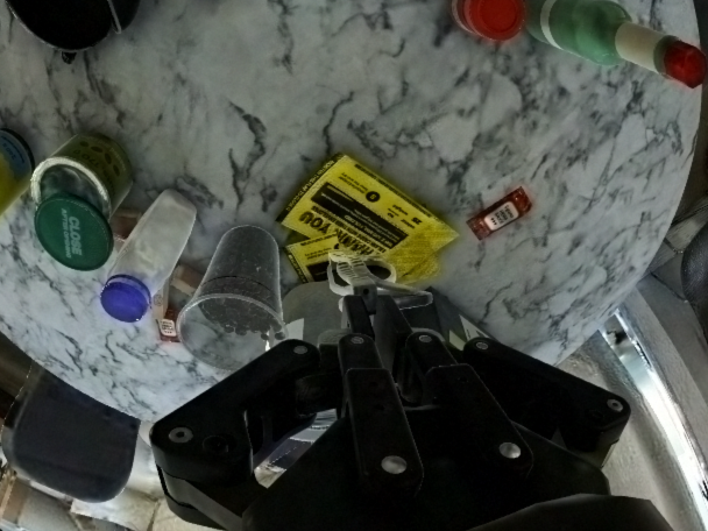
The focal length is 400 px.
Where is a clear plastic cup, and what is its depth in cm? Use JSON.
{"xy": [217, 337], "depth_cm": 37.6}
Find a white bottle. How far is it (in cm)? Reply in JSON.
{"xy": [165, 236], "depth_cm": 32.0}
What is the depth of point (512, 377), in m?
0.11
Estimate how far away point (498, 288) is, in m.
0.46
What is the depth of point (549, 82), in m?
0.30
